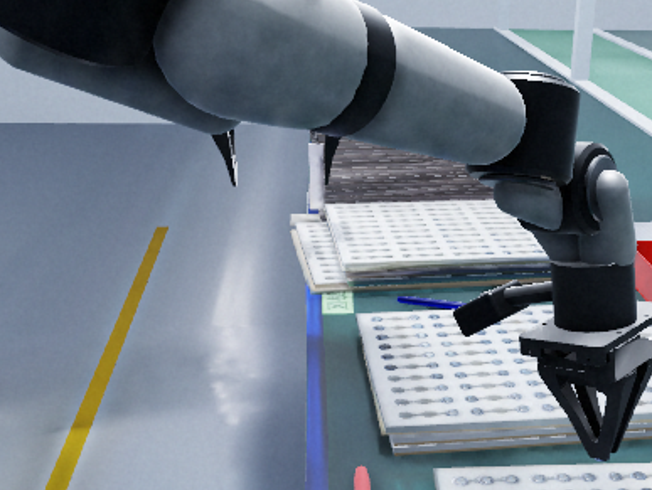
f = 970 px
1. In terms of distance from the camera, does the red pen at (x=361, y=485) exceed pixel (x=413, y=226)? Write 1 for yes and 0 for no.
0
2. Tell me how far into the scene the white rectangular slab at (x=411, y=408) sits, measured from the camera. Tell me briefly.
Roughly 79.2 cm.
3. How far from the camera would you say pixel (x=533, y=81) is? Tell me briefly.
It's about 54.9 cm away.
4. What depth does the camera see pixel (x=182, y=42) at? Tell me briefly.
Roughly 39.7 cm.
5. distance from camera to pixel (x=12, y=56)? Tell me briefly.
Roughly 41.1 cm.
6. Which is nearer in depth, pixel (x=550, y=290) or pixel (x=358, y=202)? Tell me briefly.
Pretty sure it's pixel (x=550, y=290).
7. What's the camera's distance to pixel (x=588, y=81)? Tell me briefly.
The camera is 249.4 cm from pixel (x=588, y=81).
